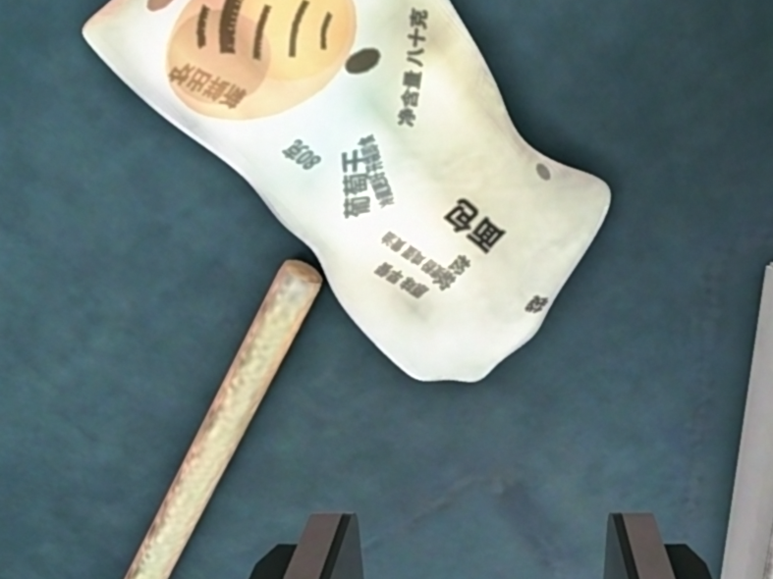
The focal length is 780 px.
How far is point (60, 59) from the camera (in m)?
0.259
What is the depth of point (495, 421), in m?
0.320
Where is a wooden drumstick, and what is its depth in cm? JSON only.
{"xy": [286, 289], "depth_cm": 27.7}
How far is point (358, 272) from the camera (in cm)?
26.7
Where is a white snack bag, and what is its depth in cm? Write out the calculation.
Position in the image: (450, 237)
Edges: (263, 199), (457, 13)
Size in pixels = √((457 - 263)² + (199 - 13)²) = 269 px
True size ≈ 8.7 cm
Depth = focal length · true size / size in pixels = 780 · 8.7 / 269 = 25.2 cm
